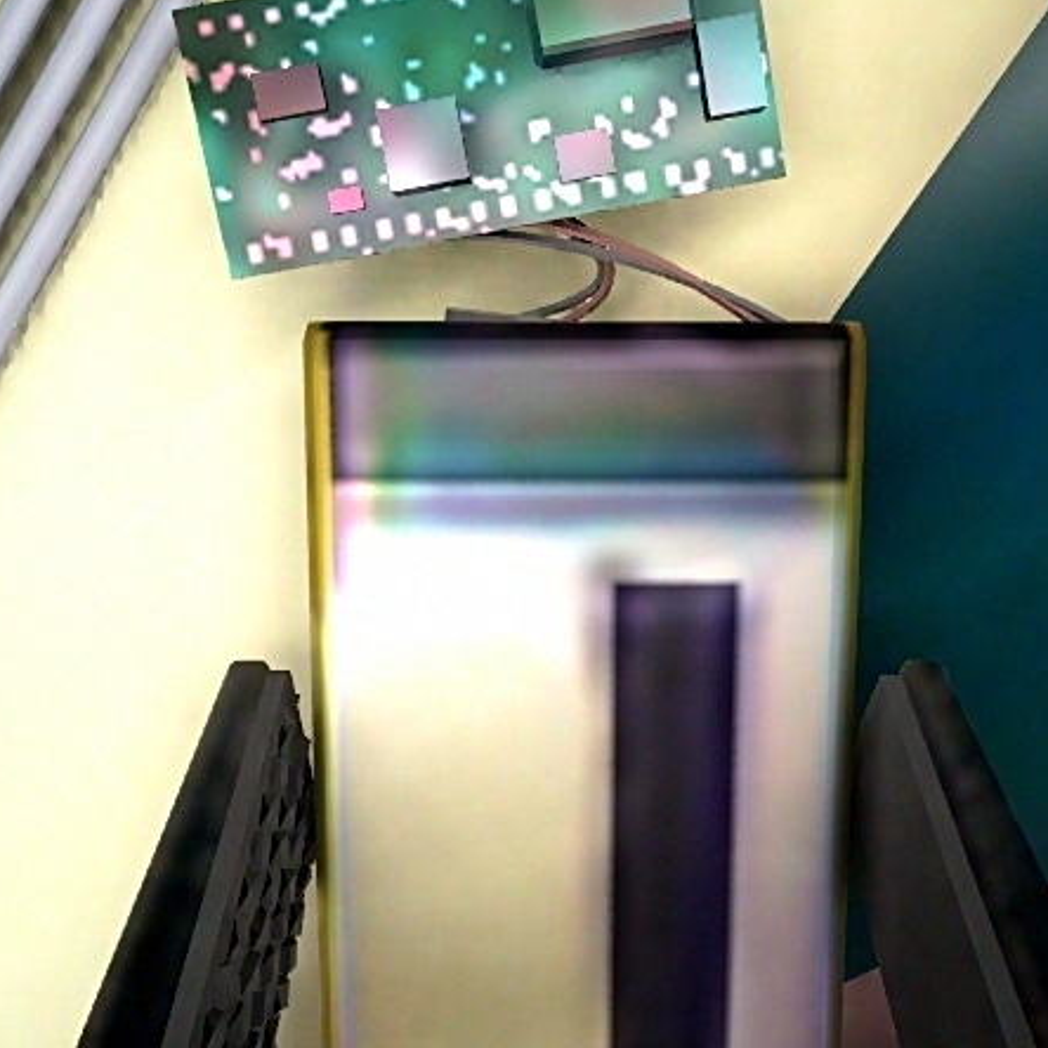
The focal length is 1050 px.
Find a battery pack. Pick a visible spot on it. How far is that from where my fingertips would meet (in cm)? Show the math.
Where the fingertips would meet: pixel (583, 745), depth ≈ 11.3 cm
Battery pack: pixel (539, 874), depth ≈ 11.0 cm
Ahead = object depth - fingertip depth = 11.0 - 11.3 = -0.3 cm
Right of the fingertips ≈ -0.5 cm
Down from the fingertips ≈ 1.3 cm
Straight-line distance = √(ahead² + right² + down²) = √((-0.3)² + (-0.5)² + 1.3²) = 1.4 cm
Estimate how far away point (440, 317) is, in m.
0.132
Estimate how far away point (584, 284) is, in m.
0.131
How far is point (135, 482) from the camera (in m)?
0.134
